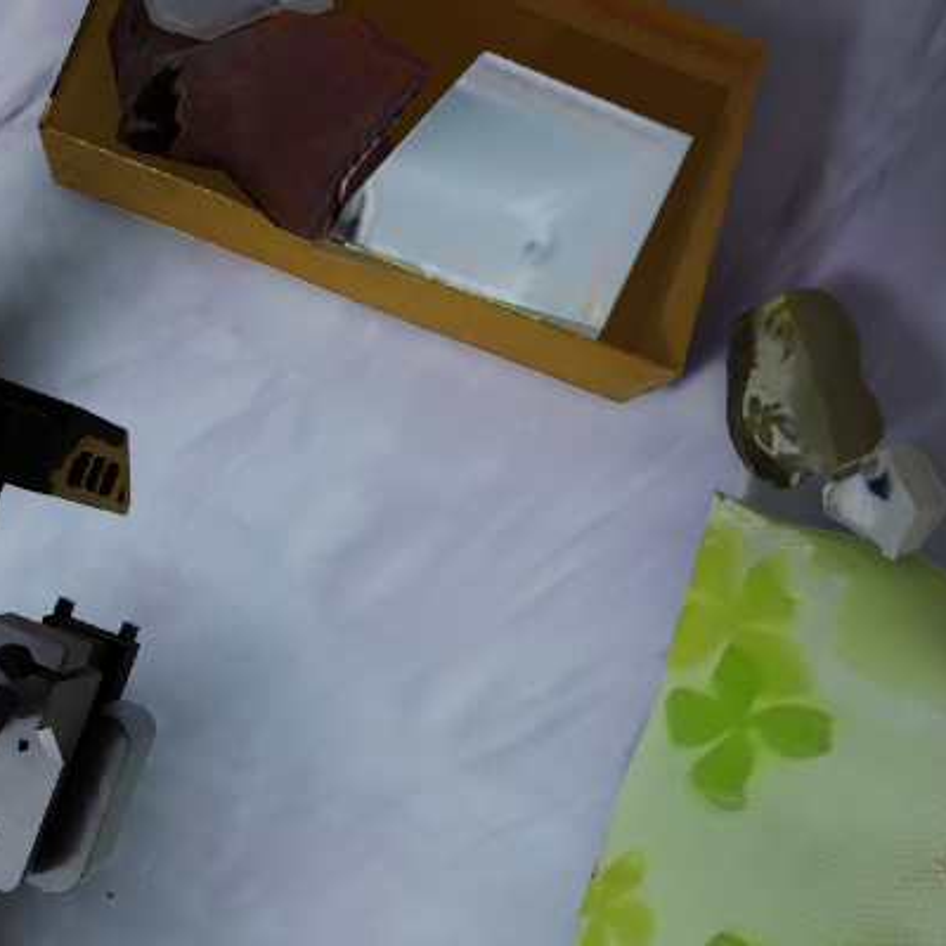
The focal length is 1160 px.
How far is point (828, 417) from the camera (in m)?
0.588
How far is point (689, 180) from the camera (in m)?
0.670
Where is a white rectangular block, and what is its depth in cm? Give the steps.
Location: (523, 199)
Edge pixels: (402, 141), (642, 241)
Size in the image = sqrt((642 - 402)^2 + (241 - 141)^2) = 260 px
Physical size ≈ 14.0 cm
Distance from the camera = focal length * physical size / size in the image = 1160 * 14.0 / 260 = 62.5 cm
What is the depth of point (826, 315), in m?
0.626
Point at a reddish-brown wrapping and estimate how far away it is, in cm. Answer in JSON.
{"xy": [310, 143], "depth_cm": 62.0}
